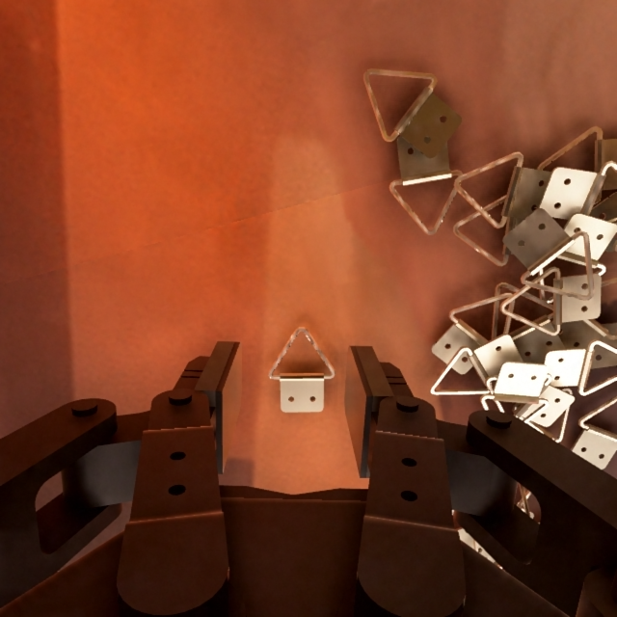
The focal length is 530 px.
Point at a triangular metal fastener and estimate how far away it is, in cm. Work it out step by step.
Position in the image: (290, 382)
Endpoints: (276, 358), (323, 388)
Apparent size = sqrt((323 - 276)^2 + (388 - 358)^2) = 56 px
Physical size ≈ 1.9 cm
Distance = focal length * physical size / apparent size = 530 * 1.9 / 56 = 18.0 cm
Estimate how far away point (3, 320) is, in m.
0.17
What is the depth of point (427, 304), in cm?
17.1
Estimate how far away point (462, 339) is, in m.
0.17
